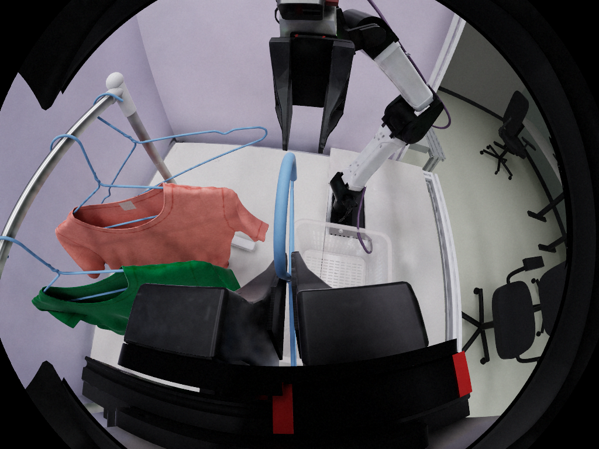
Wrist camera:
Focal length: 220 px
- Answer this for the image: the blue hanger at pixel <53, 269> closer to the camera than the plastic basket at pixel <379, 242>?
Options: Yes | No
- Yes
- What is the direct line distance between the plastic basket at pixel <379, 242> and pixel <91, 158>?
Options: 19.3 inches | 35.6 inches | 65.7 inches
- 35.6 inches
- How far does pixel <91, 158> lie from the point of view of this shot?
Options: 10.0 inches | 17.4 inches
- 17.4 inches
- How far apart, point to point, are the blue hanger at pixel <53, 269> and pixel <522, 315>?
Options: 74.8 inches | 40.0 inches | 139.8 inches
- 74.8 inches
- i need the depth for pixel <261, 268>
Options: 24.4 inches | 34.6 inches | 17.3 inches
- 24.4 inches
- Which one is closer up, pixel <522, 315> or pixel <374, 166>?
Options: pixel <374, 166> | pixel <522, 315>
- pixel <374, 166>
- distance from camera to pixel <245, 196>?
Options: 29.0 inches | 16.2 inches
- 29.0 inches
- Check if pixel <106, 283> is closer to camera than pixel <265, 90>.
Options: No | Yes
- Yes
